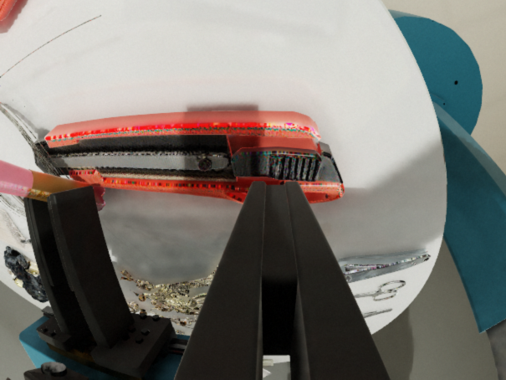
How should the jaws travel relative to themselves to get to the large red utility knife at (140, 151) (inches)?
left: 2.1, up: 0.7, forward: 0.9
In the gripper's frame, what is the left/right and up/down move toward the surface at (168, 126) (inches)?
left: 1.5, up: 1.1
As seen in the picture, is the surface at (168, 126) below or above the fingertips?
above
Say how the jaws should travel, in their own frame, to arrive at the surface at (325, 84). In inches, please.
right: 0.7, up: 1.6, forward: 0.9
